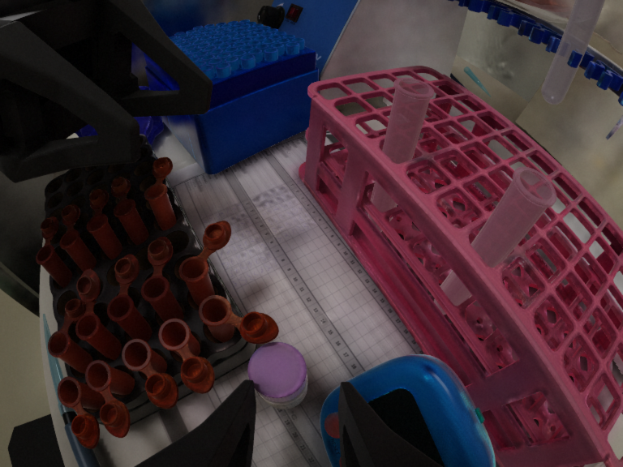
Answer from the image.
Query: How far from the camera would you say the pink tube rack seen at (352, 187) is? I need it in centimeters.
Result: About 16.0 centimeters.
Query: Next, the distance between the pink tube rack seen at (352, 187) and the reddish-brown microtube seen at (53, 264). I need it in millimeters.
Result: About 164 millimeters.
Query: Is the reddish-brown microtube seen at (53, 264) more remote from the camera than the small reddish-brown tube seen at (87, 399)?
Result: Yep.
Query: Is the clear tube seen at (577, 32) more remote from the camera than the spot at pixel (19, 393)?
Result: Nope.
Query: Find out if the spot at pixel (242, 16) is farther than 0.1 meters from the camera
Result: Yep.
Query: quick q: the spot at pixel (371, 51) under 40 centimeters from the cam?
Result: Yep.
